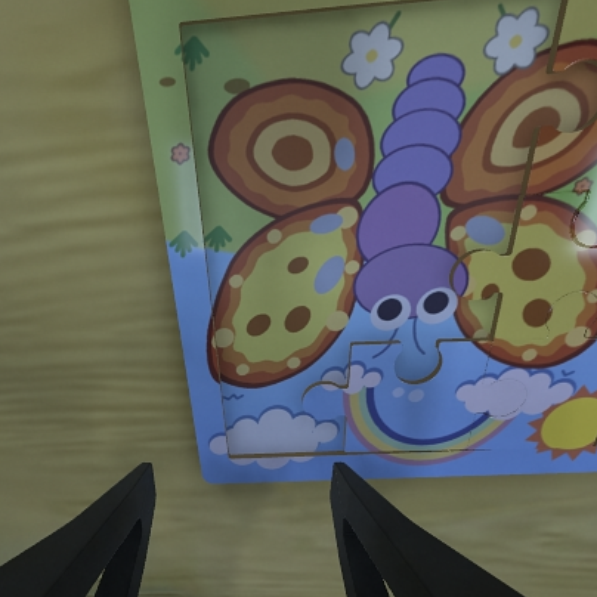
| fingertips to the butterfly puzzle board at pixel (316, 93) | 10.5 cm |
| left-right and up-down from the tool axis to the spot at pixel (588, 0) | 7.5 cm right, then 11.7 cm up |
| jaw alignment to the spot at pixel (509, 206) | 7.2 cm right, then 7.4 cm up |
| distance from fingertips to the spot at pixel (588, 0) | 14.0 cm |
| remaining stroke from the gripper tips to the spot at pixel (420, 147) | 2.3 cm |
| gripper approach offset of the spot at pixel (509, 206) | 2.2 cm |
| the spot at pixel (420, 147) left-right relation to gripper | Right |
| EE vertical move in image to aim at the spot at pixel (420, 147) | Up |
